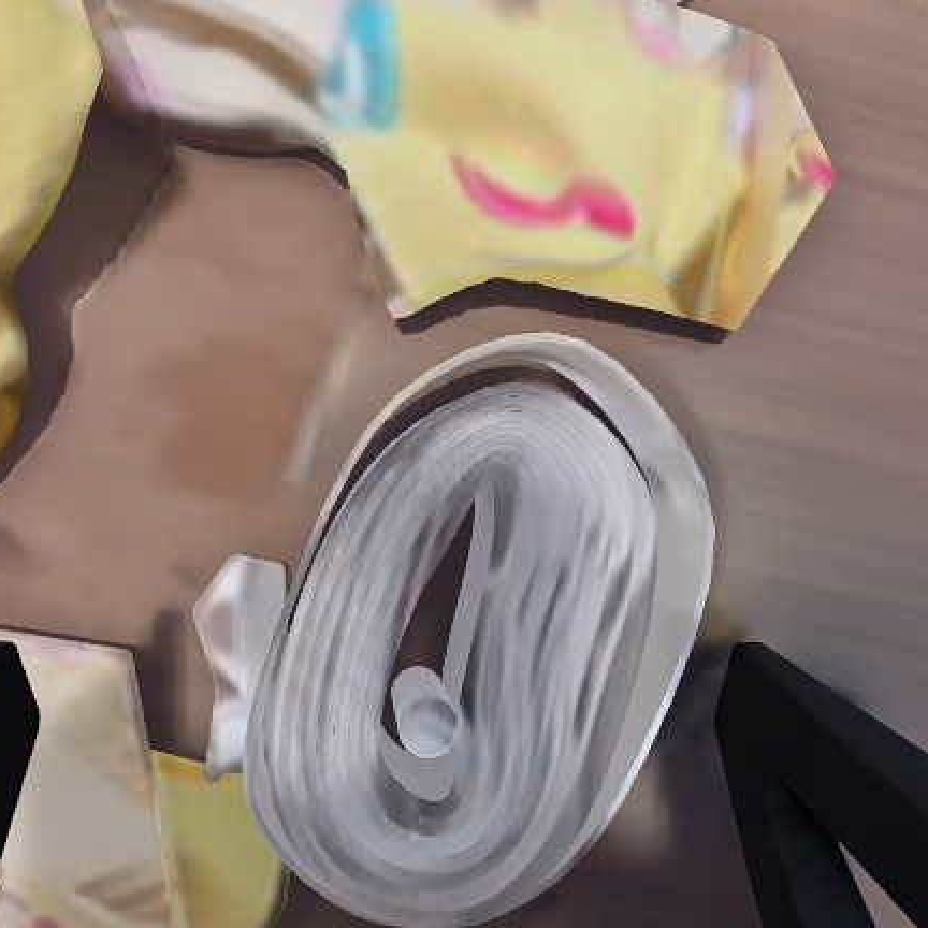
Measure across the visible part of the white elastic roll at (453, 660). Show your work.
Real size ≈ 10.1 cm
Endpoints: (268, 841), (682, 438)
Apparent size = sqrt((682 - 268)^2 + (841 - 438)^2) = 578 px
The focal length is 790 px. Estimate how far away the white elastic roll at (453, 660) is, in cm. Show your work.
Distance = focal length * real size / apparent size = 790 * 10.1 / 578 = 13.8 cm
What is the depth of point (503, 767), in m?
0.137
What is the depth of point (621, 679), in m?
0.139
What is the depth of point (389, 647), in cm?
13.6
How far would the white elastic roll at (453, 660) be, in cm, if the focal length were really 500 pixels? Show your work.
Distance = focal length * real size / apparent size = 500 * 10.1 / 578 = 8.7 cm
